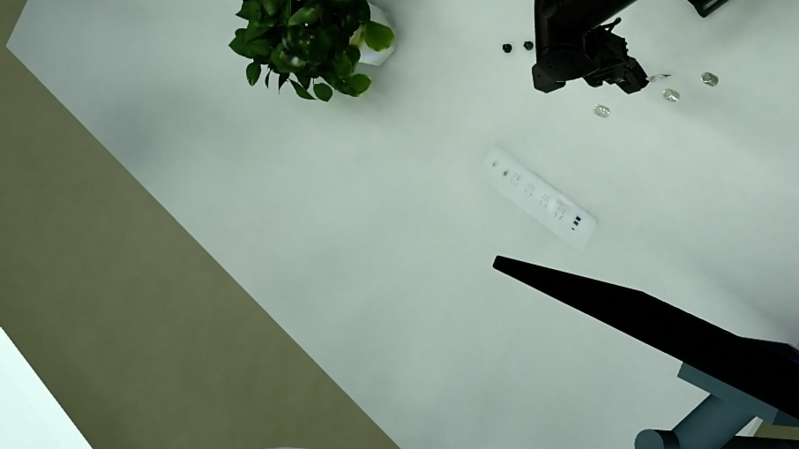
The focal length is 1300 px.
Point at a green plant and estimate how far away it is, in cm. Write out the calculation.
Location: (284, 44)
Edge pixels: (242, 3), (392, 24)
Apparent size = sqrt((392 - 242)^2 + (24 - 3)^2) = 151 px
True size ≈ 32.0 cm
Distance from the camera = focal length * true size / apparent size = 1300 * 32.0 / 151 = 275.5 cm
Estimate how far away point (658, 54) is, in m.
2.387
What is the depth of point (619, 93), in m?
2.423
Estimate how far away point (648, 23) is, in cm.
241.2
